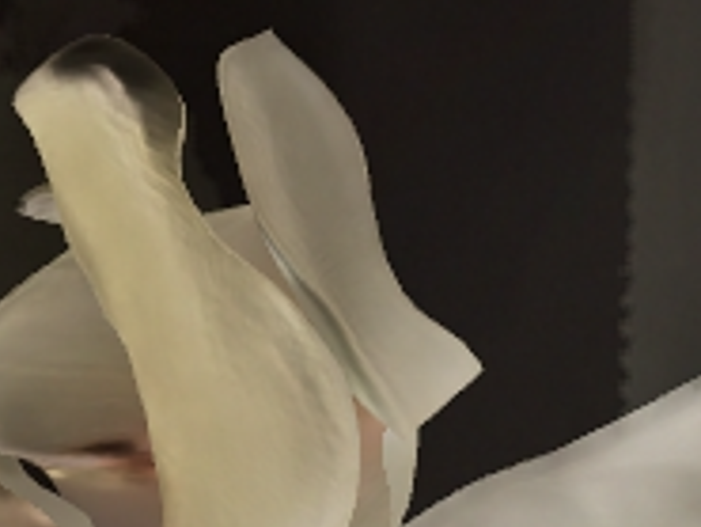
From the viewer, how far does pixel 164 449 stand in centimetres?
7.5

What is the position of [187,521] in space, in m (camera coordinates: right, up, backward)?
(-0.011, -0.018, -0.074)

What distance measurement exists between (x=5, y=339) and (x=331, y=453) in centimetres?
2.6

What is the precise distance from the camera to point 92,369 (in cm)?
8.1

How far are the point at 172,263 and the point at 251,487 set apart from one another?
1.8 cm

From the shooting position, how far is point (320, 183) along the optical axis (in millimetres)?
84

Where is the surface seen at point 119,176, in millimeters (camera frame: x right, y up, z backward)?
(-18, 7, -80)

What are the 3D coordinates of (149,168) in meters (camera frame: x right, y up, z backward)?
(-0.015, 0.007, -0.081)

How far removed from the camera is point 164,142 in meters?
0.083

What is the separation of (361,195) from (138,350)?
0.022 m

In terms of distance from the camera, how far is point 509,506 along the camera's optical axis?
7.1 centimetres

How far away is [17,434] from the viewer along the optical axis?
78 mm

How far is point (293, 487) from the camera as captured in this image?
79 mm

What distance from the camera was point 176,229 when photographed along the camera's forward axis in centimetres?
8.0

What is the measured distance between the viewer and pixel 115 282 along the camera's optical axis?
0.258ft

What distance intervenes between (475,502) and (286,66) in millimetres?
36
